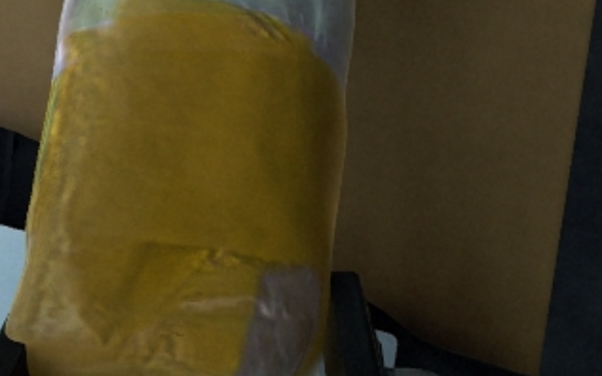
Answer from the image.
- Guess how far point (149, 86) is from the lens. I need it in centimeters. Return JSON.
- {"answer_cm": 12.9}
- how far away is the yellow-ended long tube at (173, 329) from the camera in this shot
I need it in centimeters. Return JSON.
- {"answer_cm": 11.3}
- please estimate depth for point (57, 173)
I need it in centimeters. Return JSON.
- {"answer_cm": 12.4}
- Where along the depth axis is point (207, 90), counting from the camera (centimeters)? Return JSON.
- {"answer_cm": 12.9}
- I'd like to know which is nearer the camera: point (591, 350) or point (221, 238). Return JSON.
- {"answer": "point (221, 238)"}
- What depth does the camera see point (234, 12) at (centimeters)? Return JSON.
- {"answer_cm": 13.5}
- From where this photo was taken, how far away is point (92, 18) (centimeters)? Return JSON.
- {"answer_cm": 13.6}
